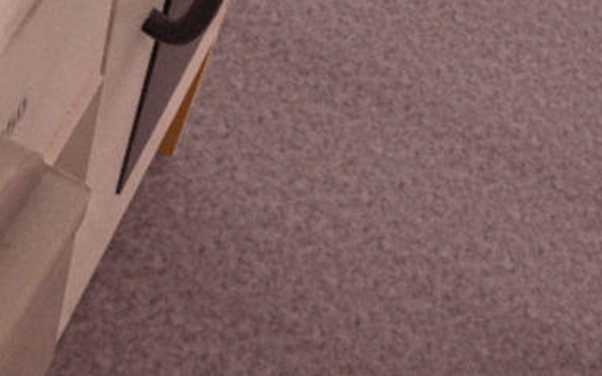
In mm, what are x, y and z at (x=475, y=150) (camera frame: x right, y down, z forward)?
(187, -41, 930)

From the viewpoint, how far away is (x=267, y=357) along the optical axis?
2.482ft

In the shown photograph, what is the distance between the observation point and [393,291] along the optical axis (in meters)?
0.82

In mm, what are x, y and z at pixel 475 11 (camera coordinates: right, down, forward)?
(207, -210, 1022)

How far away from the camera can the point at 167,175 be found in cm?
80.4

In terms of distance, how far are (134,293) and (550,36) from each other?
1.977 feet

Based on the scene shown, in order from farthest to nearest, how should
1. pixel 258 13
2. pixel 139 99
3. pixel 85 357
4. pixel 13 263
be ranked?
pixel 258 13, pixel 85 357, pixel 139 99, pixel 13 263

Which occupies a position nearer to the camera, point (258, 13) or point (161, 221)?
point (161, 221)

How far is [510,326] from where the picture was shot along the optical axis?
2.777ft

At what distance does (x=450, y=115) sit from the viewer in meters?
0.94

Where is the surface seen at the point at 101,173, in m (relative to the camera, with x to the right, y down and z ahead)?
(-0.083, -0.006, 0.348)

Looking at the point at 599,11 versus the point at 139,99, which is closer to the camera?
the point at 139,99

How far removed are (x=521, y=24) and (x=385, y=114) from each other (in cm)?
24.1

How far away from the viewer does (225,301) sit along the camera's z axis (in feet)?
2.52

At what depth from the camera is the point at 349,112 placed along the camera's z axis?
902 millimetres

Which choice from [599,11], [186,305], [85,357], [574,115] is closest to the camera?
[85,357]

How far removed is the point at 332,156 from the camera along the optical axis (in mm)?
871

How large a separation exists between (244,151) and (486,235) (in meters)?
0.26

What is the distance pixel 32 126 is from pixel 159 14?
0.10 metres

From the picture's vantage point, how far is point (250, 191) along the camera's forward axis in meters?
0.82

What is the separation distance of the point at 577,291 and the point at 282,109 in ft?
1.16

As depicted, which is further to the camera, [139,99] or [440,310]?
[440,310]

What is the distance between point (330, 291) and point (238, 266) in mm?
91
